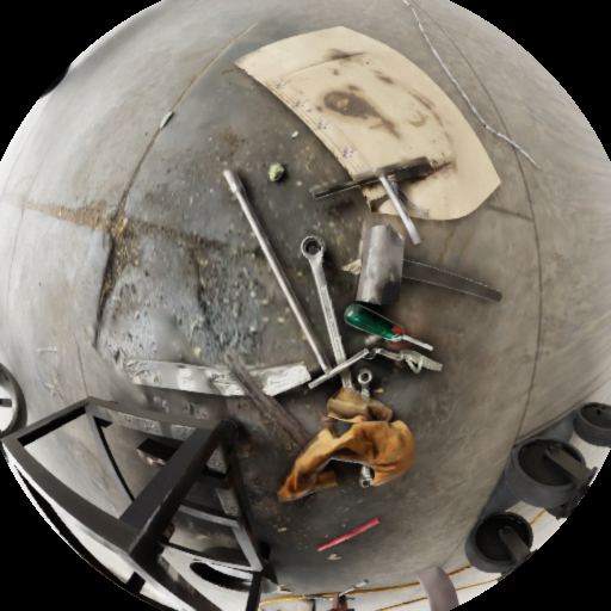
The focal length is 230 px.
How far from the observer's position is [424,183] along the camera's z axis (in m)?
0.270

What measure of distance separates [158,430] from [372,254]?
346mm

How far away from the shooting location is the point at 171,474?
14.0 centimetres

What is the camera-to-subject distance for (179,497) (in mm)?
128

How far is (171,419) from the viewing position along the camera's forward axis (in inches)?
9.34

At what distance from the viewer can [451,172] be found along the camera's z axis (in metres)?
0.268

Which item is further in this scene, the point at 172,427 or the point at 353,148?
the point at 353,148

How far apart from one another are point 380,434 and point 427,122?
19.29 inches

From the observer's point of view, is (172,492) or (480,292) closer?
(172,492)

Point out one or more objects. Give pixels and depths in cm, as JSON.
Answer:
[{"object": "black metal engine stand", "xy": [202, 463], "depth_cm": 18.2}, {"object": "green-handled screwdriver", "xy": [363, 322], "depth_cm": 26.1}, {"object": "silvery flat strip", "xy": [174, 377], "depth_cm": 28.9}, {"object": "orange rag", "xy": [395, 446], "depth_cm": 27.9}, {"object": "long silver rod", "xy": [234, 181], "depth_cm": 26.7}, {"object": "beige sheet", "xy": [360, 82], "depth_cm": 25.5}]

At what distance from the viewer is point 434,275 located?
0.260 metres

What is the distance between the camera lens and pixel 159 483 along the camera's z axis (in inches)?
4.90

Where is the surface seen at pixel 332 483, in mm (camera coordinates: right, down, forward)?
(43, 284, 293)

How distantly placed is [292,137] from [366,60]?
0.253 meters

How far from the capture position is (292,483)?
0.937 ft

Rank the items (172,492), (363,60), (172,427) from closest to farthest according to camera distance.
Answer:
(172,492)
(172,427)
(363,60)

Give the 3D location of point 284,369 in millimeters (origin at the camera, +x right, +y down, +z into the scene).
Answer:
(-26, 80, 285)

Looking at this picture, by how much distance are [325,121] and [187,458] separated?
446mm
